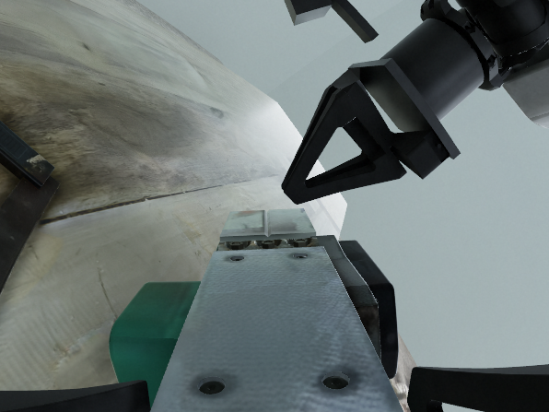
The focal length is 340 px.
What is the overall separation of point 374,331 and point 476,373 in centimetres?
8.7

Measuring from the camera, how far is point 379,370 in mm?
100

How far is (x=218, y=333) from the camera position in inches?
4.98

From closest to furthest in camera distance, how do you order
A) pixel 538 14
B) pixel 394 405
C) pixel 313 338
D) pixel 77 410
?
pixel 77 410, pixel 394 405, pixel 313 338, pixel 538 14

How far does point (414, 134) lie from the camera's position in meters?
0.185

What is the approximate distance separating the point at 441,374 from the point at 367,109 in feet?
0.501

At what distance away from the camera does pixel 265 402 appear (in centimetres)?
8.8

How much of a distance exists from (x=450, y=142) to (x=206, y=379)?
165 millimetres

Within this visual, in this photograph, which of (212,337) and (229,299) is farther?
(229,299)

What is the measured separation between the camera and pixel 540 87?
20.8 cm

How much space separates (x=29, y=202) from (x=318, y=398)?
0.222 meters

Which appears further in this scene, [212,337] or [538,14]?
[538,14]

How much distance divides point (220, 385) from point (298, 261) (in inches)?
4.36

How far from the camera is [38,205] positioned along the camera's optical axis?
0.202 meters

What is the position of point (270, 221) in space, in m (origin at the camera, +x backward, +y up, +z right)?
(-0.295, -0.014, -0.004)

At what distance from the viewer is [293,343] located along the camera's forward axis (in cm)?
11.9

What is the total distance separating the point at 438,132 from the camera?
0.546 feet

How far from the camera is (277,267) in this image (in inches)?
7.57

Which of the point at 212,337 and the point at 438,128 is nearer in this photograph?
the point at 212,337

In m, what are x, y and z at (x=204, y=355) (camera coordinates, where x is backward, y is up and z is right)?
(-0.112, -0.053, -0.025)

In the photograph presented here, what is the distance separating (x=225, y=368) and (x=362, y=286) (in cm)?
9.2

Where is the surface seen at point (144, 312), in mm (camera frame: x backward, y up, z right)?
(-161, -55, -67)

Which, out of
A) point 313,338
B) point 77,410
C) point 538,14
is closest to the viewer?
point 77,410
